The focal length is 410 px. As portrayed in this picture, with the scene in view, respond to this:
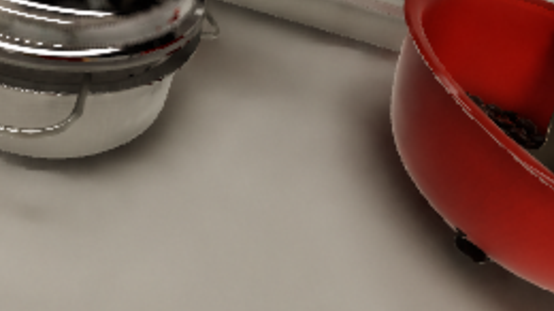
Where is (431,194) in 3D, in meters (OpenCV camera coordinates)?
(0.053, 0.015, 0.169)

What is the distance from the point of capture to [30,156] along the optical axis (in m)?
0.121

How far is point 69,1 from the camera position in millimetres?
96

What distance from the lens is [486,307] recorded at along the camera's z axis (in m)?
0.167

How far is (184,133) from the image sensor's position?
158mm

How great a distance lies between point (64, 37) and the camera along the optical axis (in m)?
0.094

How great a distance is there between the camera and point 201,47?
0.200 metres

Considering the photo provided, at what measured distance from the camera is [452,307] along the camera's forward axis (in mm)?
160

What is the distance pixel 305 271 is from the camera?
141mm

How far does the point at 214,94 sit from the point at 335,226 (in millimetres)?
74

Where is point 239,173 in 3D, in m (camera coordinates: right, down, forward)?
(-0.015, 0.007, 0.157)

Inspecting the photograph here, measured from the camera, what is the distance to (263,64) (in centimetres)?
21.1

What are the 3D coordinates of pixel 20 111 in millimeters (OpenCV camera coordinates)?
(-72, -12, 102)

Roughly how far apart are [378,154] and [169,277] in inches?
4.62

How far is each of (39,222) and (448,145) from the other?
5.12 inches
